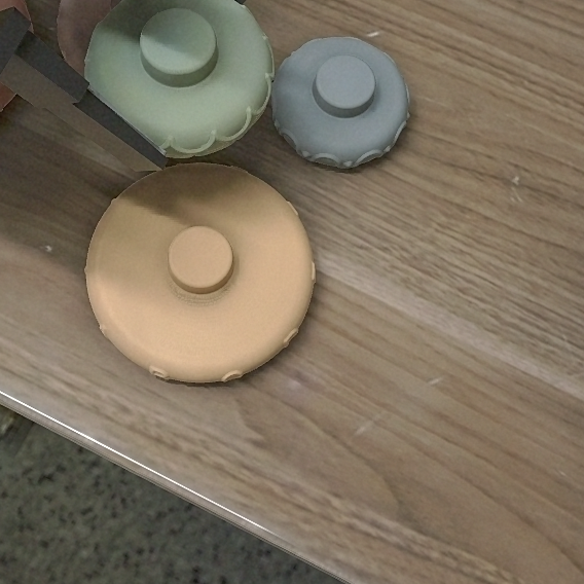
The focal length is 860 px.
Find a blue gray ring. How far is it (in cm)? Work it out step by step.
Pixel: (353, 96)
Endpoints: (271, 102), (409, 102)
Apparent size = 409 - 271 = 138 px
Actual size: about 6.0 cm
Distance from the camera = focal length * actual size / apparent size = 860 * 6.0 / 138 = 37.4 cm
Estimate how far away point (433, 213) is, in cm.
37.6
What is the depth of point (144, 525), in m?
1.17
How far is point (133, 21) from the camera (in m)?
0.30
